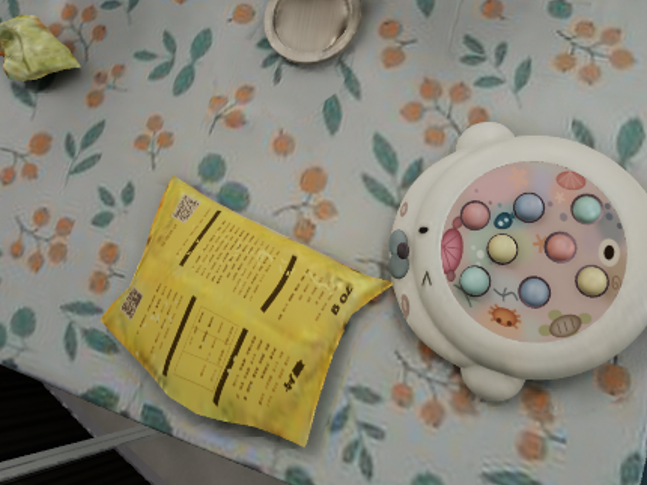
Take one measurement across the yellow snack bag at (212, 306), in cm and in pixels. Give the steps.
Physical size ≈ 20.2 cm
Opposite edges: (137, 269), (329, 365)
Apparent size = sqrt((329 - 137)^2 + (365 - 269)^2) = 215 px
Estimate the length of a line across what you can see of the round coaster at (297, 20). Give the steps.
Physical size ≈ 10.4 cm
Opposite edges: (264, 15), (362, 15)
Apparent size = 362 - 264 = 98 px
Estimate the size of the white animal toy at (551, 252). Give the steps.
Physical size ≈ 21.7 cm
Opposite edges: (472, 125), (616, 355)
Apparent size = sqrt((616 - 472)^2 + (355 - 125)^2) = 271 px
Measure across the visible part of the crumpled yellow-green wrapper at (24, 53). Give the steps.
Physical size ≈ 6.7 cm
Opposite edges: (5, 73), (48, 30)
Apparent size = sqrt((48 - 5)^2 + (73 - 30)^2) = 61 px
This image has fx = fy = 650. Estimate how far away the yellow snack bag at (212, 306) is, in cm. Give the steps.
Depth = focal length * physical size / apparent size = 650 * 20.2 / 215 = 61.1 cm
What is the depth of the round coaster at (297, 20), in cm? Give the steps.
Depth = focal length * physical size / apparent size = 650 * 10.4 / 98 = 69.0 cm
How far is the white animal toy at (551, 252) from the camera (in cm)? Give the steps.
Depth = focal length * physical size / apparent size = 650 * 21.7 / 271 = 52.0 cm
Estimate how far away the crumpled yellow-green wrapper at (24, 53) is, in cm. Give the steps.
Depth = focal length * physical size / apparent size = 650 * 6.7 / 61 = 71.4 cm
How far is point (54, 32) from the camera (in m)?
0.74
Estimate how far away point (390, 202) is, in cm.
59.5
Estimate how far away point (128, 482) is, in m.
1.12
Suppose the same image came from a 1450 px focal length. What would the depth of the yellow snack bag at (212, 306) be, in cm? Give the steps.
Depth = focal length * physical size / apparent size = 1450 * 20.2 / 215 = 136.2 cm
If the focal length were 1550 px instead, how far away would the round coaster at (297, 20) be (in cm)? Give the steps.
Depth = focal length * physical size / apparent size = 1550 * 10.4 / 98 = 164.5 cm
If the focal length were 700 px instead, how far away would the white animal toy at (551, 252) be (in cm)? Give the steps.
Depth = focal length * physical size / apparent size = 700 * 21.7 / 271 = 56.1 cm
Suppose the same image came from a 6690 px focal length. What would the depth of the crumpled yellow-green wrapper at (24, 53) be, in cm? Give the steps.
Depth = focal length * physical size / apparent size = 6690 * 6.7 / 61 = 734.8 cm
